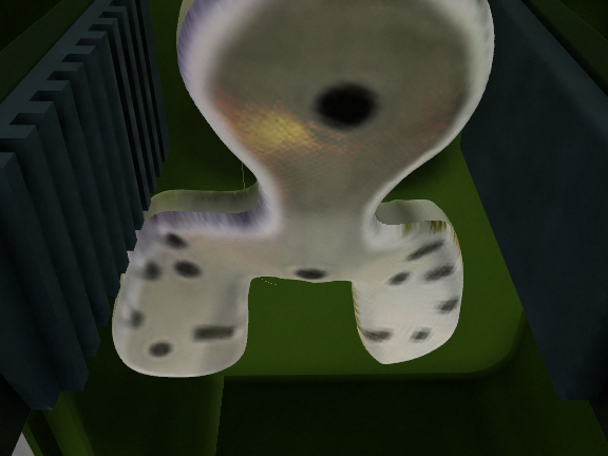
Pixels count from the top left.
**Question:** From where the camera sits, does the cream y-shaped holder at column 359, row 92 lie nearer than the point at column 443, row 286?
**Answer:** yes

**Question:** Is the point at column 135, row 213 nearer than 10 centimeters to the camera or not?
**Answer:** yes

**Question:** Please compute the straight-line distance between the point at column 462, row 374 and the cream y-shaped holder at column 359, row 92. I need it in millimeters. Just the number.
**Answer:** 187

